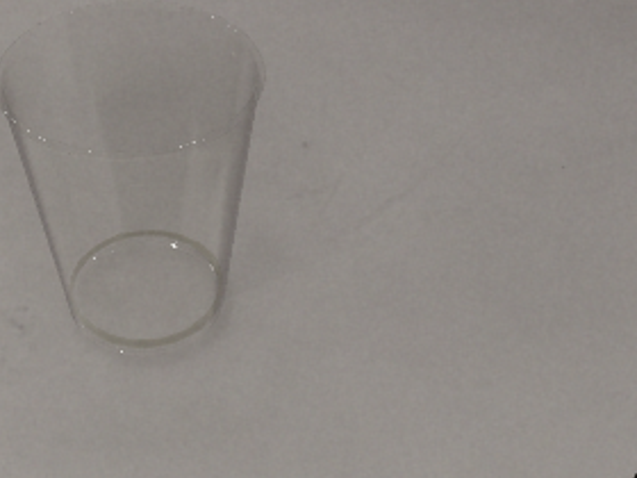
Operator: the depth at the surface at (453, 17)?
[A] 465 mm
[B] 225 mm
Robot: [A] 465 mm
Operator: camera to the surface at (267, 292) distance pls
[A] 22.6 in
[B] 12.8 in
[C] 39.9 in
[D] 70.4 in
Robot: [B] 12.8 in
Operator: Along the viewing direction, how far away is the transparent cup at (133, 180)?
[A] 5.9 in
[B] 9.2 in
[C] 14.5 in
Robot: [B] 9.2 in
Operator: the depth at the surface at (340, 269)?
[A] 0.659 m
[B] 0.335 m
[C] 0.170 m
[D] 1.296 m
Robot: [B] 0.335 m
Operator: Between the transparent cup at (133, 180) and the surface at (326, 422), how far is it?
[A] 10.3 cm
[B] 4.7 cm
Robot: [A] 10.3 cm
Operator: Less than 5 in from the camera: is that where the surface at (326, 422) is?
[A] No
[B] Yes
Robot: [A] No
